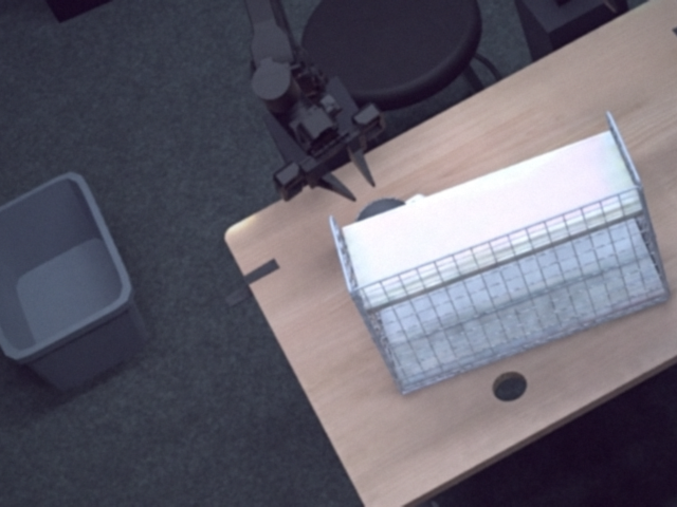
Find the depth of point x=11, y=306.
Approximately 11.9ft
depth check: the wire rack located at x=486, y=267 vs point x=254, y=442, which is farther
Point x=254, y=442
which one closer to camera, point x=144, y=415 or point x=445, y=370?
Point x=445, y=370
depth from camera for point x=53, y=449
Approximately 11.4ft
